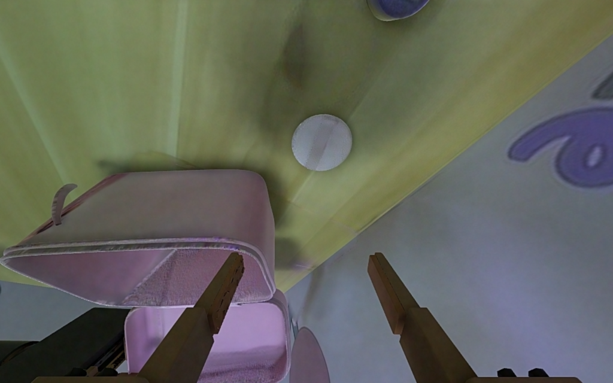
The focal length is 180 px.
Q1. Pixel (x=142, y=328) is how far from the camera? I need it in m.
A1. approximately 0.232 metres

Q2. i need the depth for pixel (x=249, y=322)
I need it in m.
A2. approximately 0.237 metres

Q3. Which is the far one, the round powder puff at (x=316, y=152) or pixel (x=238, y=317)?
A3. pixel (x=238, y=317)

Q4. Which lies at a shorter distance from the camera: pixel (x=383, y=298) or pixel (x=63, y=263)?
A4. pixel (x=383, y=298)

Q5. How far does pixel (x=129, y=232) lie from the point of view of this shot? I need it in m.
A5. approximately 0.128 metres

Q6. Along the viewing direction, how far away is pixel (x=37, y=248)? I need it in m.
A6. approximately 0.120 metres

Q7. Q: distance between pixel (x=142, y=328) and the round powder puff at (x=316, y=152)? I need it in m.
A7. approximately 0.317 metres

